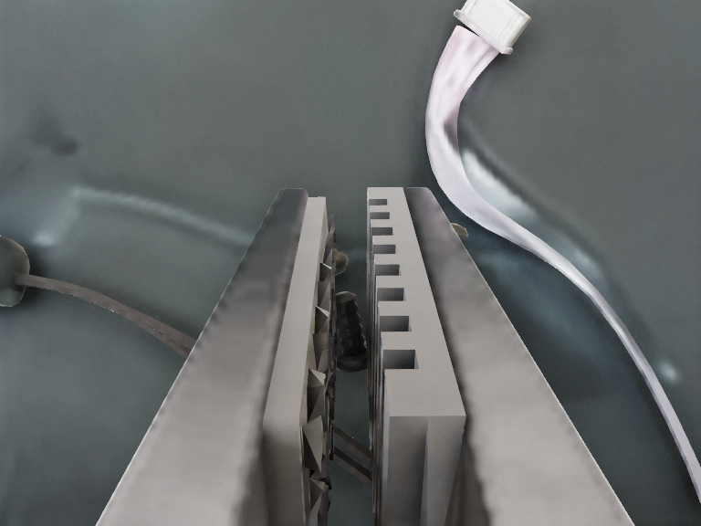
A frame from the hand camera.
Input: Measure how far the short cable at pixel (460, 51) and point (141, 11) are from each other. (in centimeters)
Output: Best guess: 6.7 cm.
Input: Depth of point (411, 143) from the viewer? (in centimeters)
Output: It's roughly 10.7 cm from the lens.
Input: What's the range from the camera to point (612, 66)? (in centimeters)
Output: Maybe 11.3 cm.
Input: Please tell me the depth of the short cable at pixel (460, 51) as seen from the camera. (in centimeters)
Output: I'd say 10.9 cm.
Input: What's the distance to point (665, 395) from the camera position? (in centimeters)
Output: Somewhere near 8.9 cm.
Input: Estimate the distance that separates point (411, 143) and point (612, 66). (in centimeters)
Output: They're about 4.6 cm apart.
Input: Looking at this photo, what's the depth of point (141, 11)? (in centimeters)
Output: Around 11.7 cm.
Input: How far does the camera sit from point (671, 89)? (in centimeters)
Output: Looks like 11.1 cm.
